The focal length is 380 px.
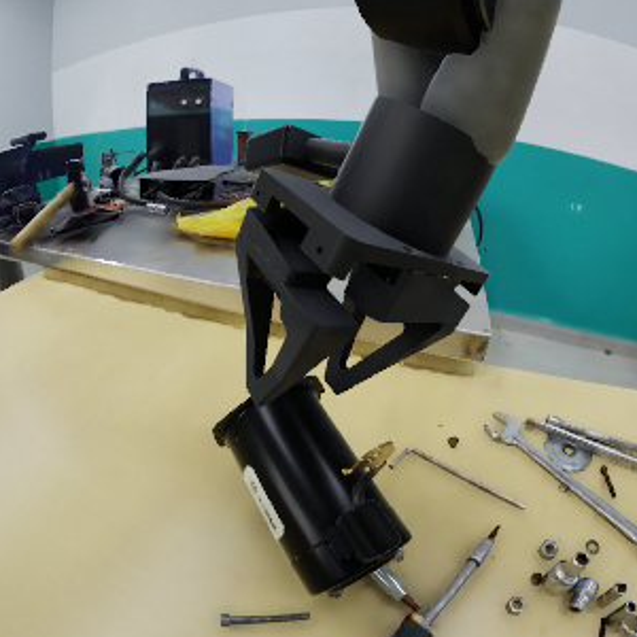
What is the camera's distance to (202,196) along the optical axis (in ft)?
2.51

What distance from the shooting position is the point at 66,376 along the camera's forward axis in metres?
0.34

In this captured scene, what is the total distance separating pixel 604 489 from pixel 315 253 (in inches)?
12.66

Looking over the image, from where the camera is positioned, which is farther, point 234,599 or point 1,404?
point 1,404

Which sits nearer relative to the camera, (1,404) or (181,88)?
(1,404)

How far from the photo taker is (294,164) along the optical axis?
18.6 cm

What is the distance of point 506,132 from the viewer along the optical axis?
0.11m

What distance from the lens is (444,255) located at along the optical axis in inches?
5.63

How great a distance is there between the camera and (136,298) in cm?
50.4

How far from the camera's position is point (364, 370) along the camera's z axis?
0.20m

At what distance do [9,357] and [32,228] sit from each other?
0.34 metres

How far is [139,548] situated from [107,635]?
6.7cm

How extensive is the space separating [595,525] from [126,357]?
474mm

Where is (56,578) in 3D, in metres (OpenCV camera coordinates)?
(-0.163, 0.171, 0.161)

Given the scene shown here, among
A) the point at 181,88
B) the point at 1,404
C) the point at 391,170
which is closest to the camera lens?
the point at 391,170

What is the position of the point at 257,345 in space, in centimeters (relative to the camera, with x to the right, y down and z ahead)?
(-2.8, 1.2, 17.2)

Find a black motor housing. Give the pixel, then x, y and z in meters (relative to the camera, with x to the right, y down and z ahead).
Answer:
(300,463), at (-0.008, 0.073, 0.180)

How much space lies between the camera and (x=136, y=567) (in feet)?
0.61

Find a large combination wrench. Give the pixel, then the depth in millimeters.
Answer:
(625, 527), 195 millimeters
